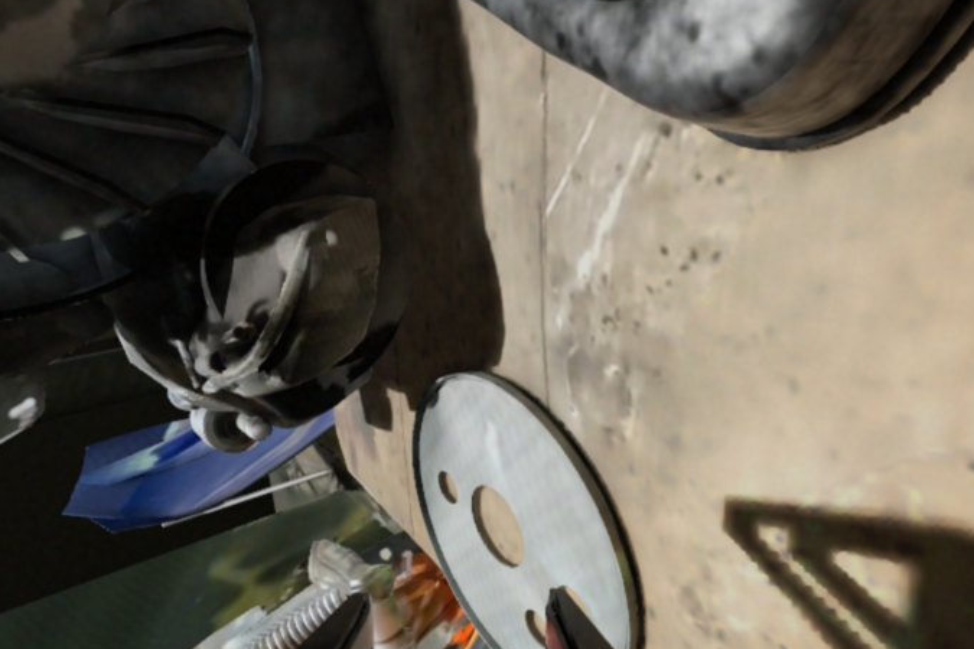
### Is the round plate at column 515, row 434 on the left or right of the gripper as seen in the photo? Use a full sentence.
To bring the tool in line with the round plate, nudge it right.

### What's the left/right, up/down, in/out move that gets the jaws onto the point at column 173, row 201? Measure in cm. Use a full sentence.
Measured from the fingertips in the gripper frame, the point at column 173, row 201 lies 12.5 centimeters to the left, 9.3 centimeters up and 12.9 centimeters forward.

### What tool-frame translation puts the tip on the point at column 319, row 104? Measure in cm. Use a full sentence.
The displacement from the fingertips to the point at column 319, row 104 in the end-effector frame is 8.1 centimeters to the left, 14.0 centimeters up and 20.3 centimeters forward.

### Horizontally speaking, is the point at column 504, row 496 right of the tool tip?
Yes

### Tool tip moves 27 centimeters along its heading. Still short of the round plate afterwards?
No

### In the direction the fingers point, how far is the point at column 504, row 496 ahead of the jaws? Measure in cm. Use a full sentence.
Only counting the approach direction, the point at column 504, row 496 is forward of the fingertip plane by 15.4 centimeters.

